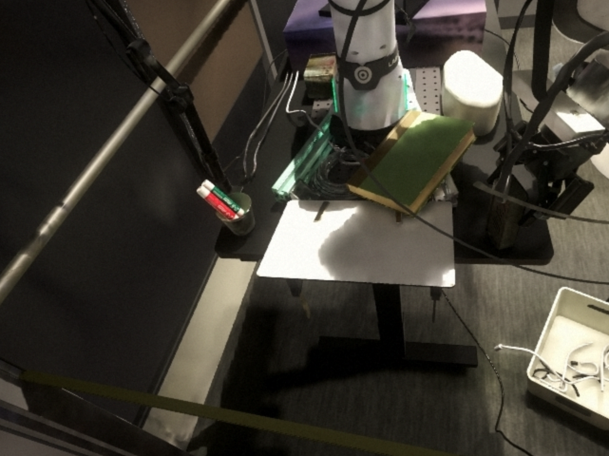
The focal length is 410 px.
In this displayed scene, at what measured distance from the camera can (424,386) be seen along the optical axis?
1496 mm

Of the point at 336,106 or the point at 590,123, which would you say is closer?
the point at 590,123

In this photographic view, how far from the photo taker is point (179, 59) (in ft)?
4.924

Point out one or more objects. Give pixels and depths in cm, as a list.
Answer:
- cable coil (340, 156): 85.9 cm
- white flat board (367, 228): 69.6 cm

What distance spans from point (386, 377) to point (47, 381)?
1.122m

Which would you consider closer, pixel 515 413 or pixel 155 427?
pixel 515 413

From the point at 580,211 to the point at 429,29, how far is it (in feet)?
4.394

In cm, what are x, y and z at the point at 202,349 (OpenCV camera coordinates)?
(-43.2, 51.8, 179.1)

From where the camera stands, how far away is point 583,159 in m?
0.518

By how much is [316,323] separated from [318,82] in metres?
1.074

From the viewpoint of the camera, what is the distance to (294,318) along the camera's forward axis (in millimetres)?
1788

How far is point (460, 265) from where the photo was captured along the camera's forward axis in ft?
5.812

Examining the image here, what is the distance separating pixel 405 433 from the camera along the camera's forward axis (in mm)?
1414

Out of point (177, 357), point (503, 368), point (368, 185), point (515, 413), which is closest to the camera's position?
point (368, 185)

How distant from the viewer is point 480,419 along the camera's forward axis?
138.9 centimetres

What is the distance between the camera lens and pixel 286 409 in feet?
5.102

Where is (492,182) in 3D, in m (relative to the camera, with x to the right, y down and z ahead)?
(0.299, -0.072, 0.644)

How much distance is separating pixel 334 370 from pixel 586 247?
117.1cm
